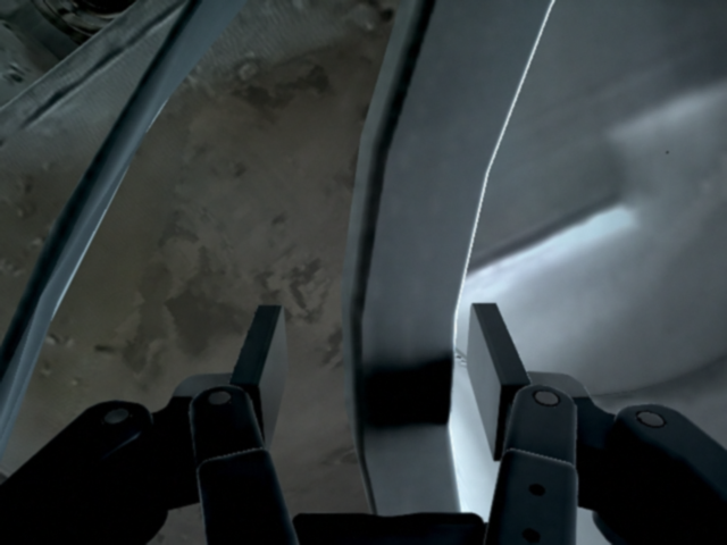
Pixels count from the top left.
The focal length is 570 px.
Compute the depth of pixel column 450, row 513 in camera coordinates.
9.0 centimeters
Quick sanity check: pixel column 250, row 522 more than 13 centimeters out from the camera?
no
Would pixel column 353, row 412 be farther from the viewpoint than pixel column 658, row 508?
yes
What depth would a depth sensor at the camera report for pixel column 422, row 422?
13.8 centimeters
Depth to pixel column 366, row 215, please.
11.8 centimeters
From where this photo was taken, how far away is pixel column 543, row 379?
12.6 centimeters
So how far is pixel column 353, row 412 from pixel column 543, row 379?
4.5 centimeters
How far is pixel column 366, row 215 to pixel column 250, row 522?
6.3 centimeters
